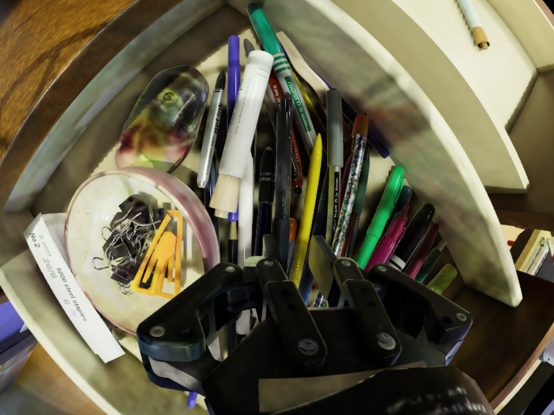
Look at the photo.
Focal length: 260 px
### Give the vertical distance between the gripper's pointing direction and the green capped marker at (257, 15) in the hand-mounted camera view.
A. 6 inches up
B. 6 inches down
A.

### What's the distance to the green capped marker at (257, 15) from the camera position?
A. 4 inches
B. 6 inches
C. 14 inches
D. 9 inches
B.

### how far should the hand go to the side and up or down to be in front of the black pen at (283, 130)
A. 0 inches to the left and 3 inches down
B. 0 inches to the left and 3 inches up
B.

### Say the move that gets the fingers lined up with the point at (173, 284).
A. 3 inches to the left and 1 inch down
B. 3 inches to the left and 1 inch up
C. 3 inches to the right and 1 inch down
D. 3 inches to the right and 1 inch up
A.

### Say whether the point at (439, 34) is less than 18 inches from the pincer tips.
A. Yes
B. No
A.

